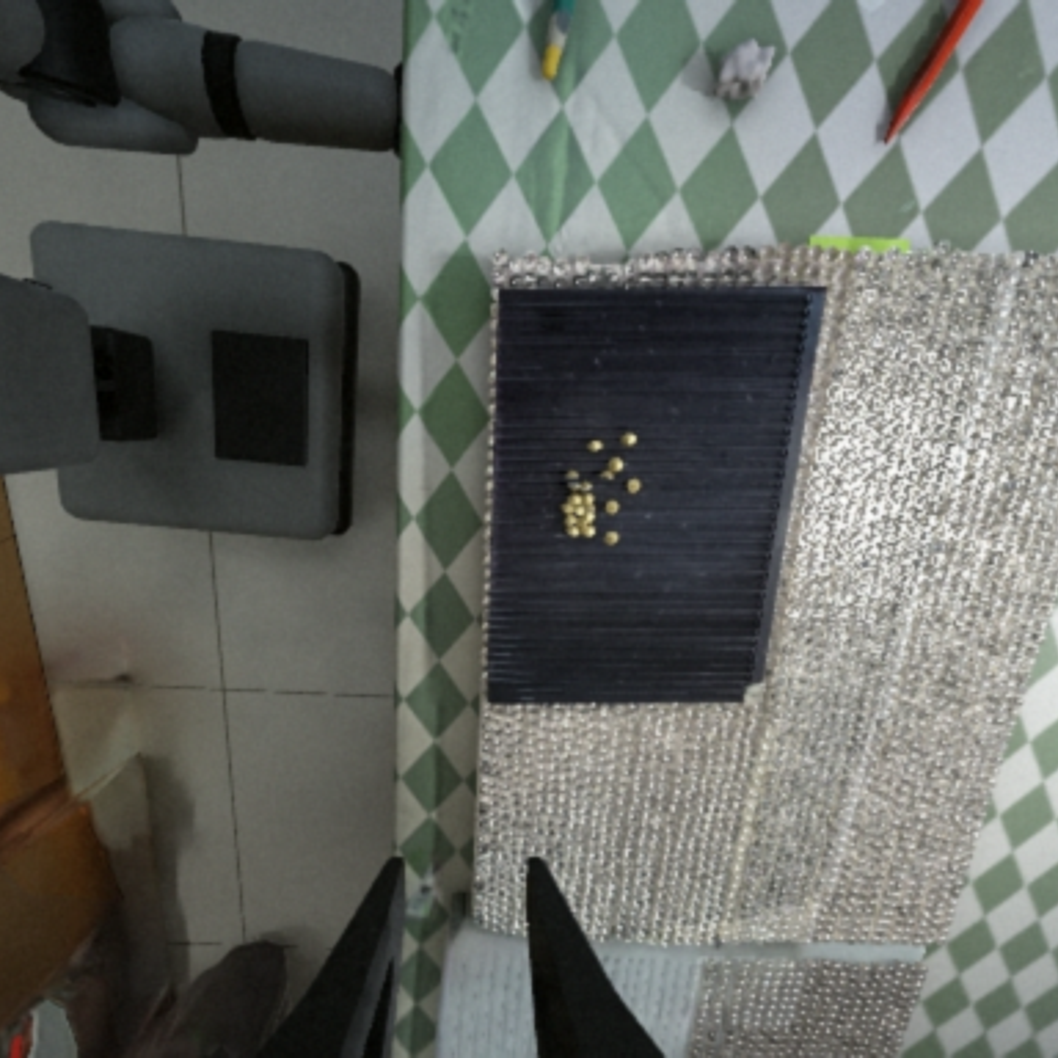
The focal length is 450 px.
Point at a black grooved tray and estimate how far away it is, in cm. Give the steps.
Pixel: (637, 359)
Edge pixels: (649, 702), (661, 286)
Span in pixels = √((661 − 649)² + (702 − 286)²) = 416 px
True span ≈ 19.9 cm
Depth = focal length × true span ÷ span in pixels = 450 × 19.9 ÷ 416 = 21.5 cm
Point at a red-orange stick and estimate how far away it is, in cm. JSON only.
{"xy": [913, 95], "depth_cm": 19.5}
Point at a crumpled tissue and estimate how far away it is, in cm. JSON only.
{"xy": [756, 59], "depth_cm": 18.5}
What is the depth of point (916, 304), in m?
0.199
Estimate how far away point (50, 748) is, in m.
1.105
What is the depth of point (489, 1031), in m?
0.310
